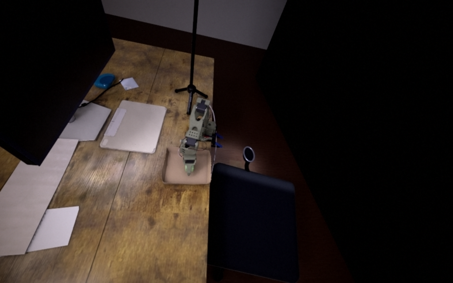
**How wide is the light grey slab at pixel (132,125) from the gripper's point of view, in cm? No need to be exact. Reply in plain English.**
I'd put it at 22cm.

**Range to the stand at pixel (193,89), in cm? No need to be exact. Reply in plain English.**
91cm from the camera.

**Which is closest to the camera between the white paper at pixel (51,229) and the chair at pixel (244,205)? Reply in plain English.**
The white paper sits closer.

